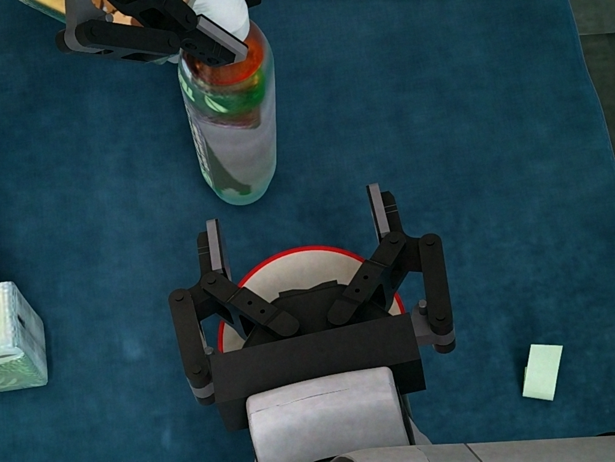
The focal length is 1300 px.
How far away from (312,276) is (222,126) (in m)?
0.108

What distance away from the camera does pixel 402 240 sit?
26.78 inches

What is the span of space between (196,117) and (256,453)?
28.0 centimetres

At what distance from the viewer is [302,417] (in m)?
0.538

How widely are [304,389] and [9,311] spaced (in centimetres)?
33.5

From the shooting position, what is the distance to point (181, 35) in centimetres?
67.1

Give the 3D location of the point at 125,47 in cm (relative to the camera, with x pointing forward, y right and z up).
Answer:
(63.9, -8.9, 9.0)

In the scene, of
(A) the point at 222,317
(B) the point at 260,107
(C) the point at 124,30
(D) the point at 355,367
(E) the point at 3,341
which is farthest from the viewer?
(E) the point at 3,341

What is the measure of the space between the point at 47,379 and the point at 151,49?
0.306 meters

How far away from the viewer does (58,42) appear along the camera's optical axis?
0.637 metres

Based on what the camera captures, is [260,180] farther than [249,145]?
Yes

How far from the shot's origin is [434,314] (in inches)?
25.50

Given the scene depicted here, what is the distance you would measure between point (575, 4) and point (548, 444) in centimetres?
130.7

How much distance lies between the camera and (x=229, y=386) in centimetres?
56.2

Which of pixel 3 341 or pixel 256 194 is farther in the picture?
pixel 256 194

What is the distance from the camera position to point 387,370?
0.547 meters

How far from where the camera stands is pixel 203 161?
0.839 metres

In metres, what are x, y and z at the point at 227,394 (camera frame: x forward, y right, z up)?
(0.560, -0.034, -0.070)

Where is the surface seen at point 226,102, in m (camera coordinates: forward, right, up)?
(0.742, -0.046, 0.073)

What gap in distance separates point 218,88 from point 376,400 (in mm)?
258

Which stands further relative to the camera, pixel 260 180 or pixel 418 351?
pixel 260 180

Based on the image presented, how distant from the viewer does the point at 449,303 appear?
65.1 cm

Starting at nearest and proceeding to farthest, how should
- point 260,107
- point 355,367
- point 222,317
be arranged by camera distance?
1. point 355,367
2. point 222,317
3. point 260,107
